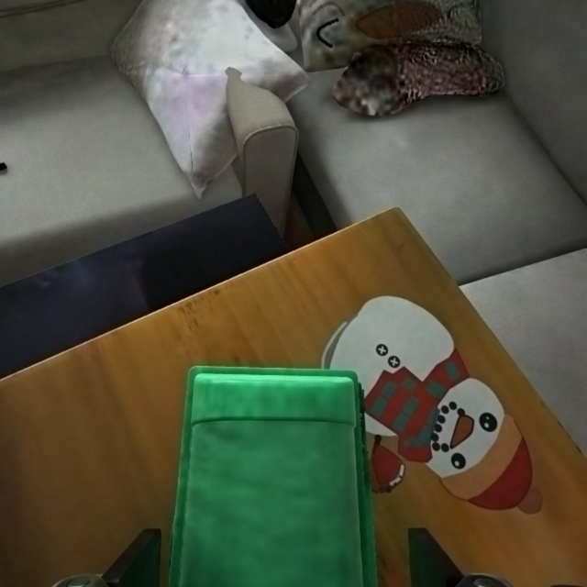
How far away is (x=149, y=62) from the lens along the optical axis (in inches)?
41.73

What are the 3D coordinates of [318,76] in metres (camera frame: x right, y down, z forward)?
(0.065, -0.562, 1.125)

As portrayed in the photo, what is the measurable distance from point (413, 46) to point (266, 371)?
1122mm

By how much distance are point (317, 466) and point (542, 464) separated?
0.598 ft

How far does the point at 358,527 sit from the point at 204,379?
0.079 metres

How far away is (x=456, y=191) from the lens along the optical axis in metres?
1.010

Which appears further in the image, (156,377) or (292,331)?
(292,331)

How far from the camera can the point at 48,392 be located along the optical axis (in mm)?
249

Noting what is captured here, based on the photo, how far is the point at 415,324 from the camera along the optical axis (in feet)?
0.953

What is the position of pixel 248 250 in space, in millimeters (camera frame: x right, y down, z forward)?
(-94, -88, 898)

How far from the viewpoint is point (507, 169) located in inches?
41.49

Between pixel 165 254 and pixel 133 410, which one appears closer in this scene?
pixel 133 410

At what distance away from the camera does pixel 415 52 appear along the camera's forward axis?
1064 mm

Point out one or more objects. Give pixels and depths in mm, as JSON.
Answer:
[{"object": "white pillow", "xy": [163, 62], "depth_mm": 1034}, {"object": "reddish-brown cushion", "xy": [387, 89], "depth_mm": 1059}]

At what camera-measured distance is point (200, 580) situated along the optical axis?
14.0 centimetres

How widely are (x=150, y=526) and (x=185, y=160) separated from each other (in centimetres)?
91.4

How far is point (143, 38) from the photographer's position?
1.056m

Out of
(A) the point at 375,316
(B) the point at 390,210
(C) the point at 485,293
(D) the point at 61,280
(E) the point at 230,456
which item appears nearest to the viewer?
(E) the point at 230,456
